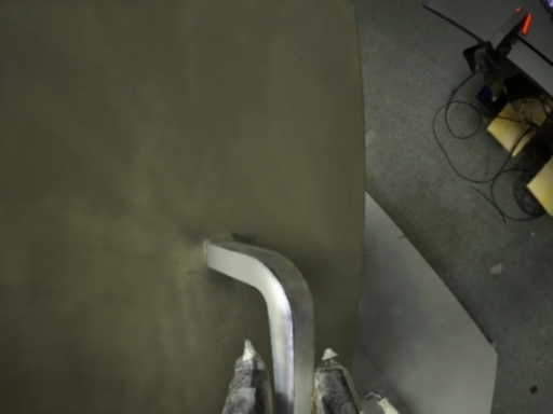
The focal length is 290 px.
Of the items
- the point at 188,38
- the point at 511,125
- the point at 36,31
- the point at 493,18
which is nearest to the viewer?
the point at 36,31

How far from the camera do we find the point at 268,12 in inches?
3.41

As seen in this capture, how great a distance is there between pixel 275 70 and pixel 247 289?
0.074 m

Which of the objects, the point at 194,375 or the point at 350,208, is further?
the point at 350,208

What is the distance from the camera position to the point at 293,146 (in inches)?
3.93

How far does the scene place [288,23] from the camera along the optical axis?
3.75 inches

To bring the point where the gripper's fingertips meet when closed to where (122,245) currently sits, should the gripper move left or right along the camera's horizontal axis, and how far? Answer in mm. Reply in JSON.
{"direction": "left", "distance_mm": 39}

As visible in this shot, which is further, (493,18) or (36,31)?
(493,18)

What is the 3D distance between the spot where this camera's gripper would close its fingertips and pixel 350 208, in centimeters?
8.6

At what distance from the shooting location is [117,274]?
0.056 metres

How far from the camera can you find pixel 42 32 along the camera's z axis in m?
0.038

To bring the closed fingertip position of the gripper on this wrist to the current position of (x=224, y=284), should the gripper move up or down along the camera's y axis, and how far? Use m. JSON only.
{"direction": "up", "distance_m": 0.032}

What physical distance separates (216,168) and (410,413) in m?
0.556

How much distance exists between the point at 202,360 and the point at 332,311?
2.82 inches

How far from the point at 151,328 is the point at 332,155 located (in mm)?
95

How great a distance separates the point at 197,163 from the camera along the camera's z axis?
0.071m

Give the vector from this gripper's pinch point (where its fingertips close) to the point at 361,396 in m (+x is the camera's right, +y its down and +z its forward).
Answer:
(0.130, 0.247, 0.297)

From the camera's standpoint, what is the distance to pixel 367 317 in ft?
1.745

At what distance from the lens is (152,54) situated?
0.059 metres

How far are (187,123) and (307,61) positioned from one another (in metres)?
0.063

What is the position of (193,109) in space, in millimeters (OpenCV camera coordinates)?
(-22, -26, 69)

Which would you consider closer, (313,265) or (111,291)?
(111,291)

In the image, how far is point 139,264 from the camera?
6.1 centimetres

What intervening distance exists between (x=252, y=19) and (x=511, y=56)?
42.1 centimetres

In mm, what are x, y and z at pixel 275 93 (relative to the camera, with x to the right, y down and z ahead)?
(0, -39, 92)

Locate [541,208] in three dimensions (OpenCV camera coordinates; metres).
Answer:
(0.952, 0.006, 0.709)

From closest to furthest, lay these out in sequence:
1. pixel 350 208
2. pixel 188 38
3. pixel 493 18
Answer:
pixel 188 38 → pixel 350 208 → pixel 493 18
